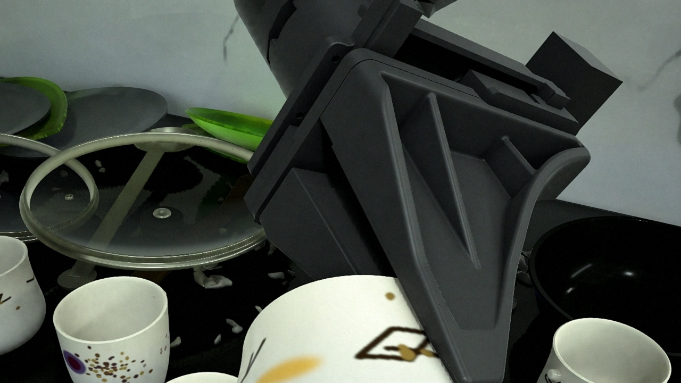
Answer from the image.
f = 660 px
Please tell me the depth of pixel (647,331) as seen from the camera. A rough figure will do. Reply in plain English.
Relative to the camera, pixel (647,331) sits at a depth of 51 cm.
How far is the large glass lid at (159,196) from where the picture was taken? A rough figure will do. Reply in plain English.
The camera sees the large glass lid at (159,196) at a depth of 62 cm.
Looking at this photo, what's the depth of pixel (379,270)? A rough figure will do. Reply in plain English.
The range from the camera to pixel (379,270) is 16 cm.
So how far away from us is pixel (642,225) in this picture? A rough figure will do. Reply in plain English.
Along the camera's viewing axis, pixel (642,225) is 55 cm out.
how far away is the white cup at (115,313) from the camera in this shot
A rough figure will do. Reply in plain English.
The white cup at (115,313) sits 44 cm from the camera.
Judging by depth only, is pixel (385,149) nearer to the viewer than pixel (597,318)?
Yes.
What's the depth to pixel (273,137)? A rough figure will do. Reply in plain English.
From the lens, pixel (273,137) is about 19 cm away.
